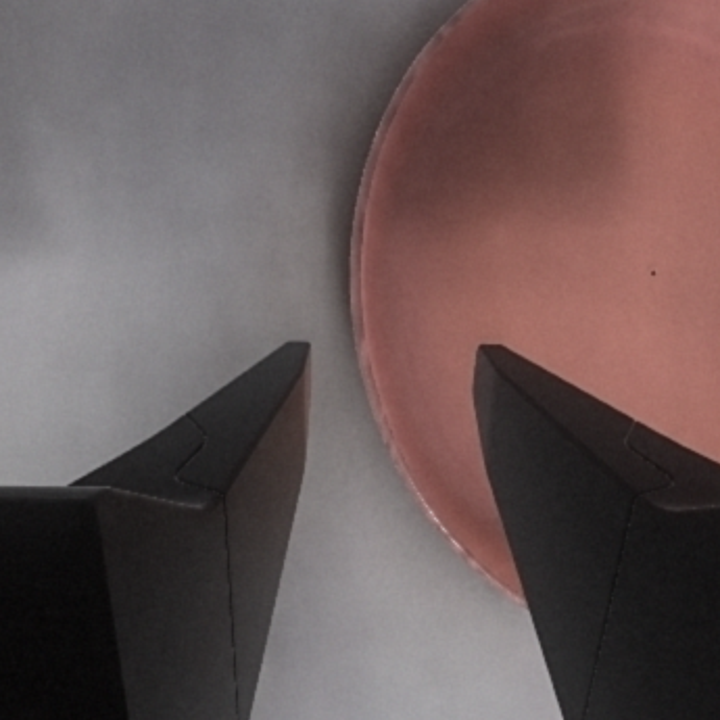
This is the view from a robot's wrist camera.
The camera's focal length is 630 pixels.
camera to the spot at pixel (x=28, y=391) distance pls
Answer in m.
0.163 meters
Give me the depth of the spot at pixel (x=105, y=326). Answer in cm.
16.6 centimeters
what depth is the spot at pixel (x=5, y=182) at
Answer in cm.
15.8 centimeters
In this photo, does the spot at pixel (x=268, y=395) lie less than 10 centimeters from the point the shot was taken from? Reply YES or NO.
YES
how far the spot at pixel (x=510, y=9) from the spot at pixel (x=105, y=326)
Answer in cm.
14.2 centimeters
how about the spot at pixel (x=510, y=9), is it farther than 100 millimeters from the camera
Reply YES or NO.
YES
